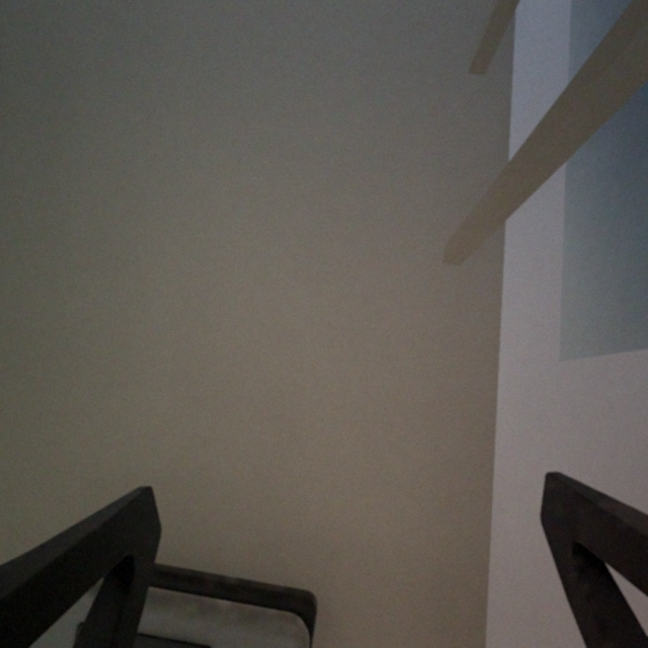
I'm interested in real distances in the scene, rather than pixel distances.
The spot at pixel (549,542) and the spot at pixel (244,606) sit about 77 centimetres from each other.
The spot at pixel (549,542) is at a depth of 11 centimetres.
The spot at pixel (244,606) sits 75 centimetres from the camera.
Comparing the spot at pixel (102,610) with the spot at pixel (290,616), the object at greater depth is the spot at pixel (290,616).
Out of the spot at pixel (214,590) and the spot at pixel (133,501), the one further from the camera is the spot at pixel (214,590).
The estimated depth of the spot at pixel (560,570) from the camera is 10 centimetres.
